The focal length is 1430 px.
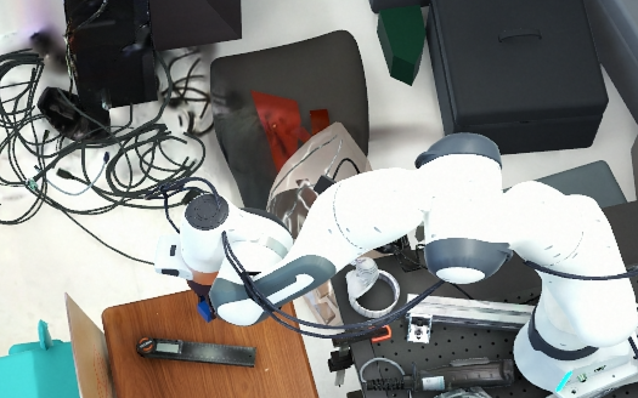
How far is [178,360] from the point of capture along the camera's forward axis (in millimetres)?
2585

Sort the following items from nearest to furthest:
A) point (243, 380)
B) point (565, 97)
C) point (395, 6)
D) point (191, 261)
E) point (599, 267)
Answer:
point (599, 267) < point (191, 261) < point (243, 380) < point (565, 97) < point (395, 6)

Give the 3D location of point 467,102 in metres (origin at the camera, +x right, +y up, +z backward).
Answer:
(0.362, 0.236, -3.497)

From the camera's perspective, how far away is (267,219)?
226.6 cm

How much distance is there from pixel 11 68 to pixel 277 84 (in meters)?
0.734

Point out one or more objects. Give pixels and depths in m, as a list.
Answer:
- angle ruler [241,357]: 2.582 m
- white rounded gadget [366,278]: 2.614 m
- dark grey handheld controller [478,374]: 2.553 m

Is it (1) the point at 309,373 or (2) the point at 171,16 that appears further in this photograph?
(2) the point at 171,16

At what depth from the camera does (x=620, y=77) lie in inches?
147.43

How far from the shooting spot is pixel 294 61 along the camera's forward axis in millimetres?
3643

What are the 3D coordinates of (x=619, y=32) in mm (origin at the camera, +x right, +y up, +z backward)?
(770, 429, -3680)

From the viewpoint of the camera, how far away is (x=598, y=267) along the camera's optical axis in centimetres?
214.4

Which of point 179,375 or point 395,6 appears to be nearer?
point 179,375

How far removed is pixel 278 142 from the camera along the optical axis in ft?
11.508

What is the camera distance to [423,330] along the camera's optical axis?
262.6 cm

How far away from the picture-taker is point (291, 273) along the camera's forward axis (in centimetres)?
211.3

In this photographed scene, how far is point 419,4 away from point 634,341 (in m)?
1.570

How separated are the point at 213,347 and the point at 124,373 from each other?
16.5cm

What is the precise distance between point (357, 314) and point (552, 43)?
1.225 m
